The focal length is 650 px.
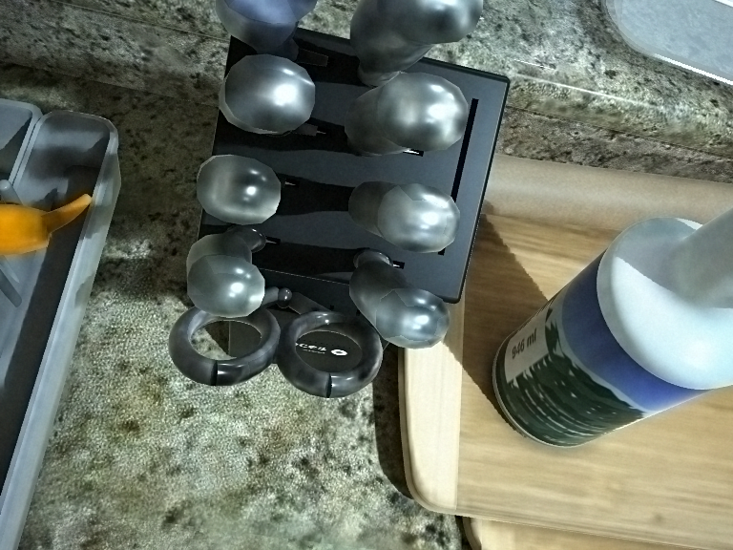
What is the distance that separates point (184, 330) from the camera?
0.26 m

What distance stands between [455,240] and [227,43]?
0.852 ft

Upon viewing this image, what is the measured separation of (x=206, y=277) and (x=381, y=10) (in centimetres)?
8.7

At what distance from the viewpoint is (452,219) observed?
18.8 centimetres

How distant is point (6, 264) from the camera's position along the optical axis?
1.172 feet

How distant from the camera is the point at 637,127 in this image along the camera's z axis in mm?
483

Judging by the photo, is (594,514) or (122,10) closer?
(594,514)

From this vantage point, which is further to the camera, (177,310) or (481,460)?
(177,310)

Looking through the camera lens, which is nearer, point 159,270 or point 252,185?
point 252,185

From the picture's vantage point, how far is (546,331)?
14.12 inches

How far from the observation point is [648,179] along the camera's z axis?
483 millimetres

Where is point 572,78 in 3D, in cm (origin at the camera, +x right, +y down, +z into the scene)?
(14.7, -14.0, 46.1)

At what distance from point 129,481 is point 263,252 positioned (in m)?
0.19

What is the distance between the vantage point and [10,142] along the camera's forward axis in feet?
1.36

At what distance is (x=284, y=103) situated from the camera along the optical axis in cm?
18.1

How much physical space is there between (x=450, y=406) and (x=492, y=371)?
0.04m

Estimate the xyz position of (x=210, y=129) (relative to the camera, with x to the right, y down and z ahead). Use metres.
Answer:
(-0.125, -0.116, 0.516)
